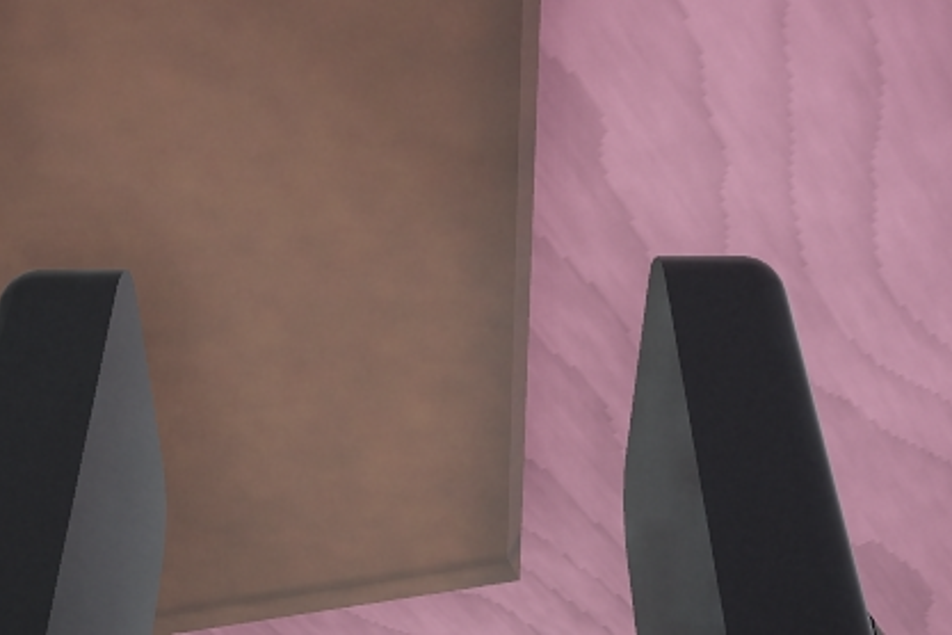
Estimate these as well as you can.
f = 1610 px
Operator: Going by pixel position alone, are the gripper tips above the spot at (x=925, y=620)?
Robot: yes
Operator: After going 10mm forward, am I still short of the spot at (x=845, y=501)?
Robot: yes
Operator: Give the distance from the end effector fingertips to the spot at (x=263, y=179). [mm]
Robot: roughly 19mm
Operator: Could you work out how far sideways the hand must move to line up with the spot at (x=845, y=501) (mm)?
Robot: right 37mm
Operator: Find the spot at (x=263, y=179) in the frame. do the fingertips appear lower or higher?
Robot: lower
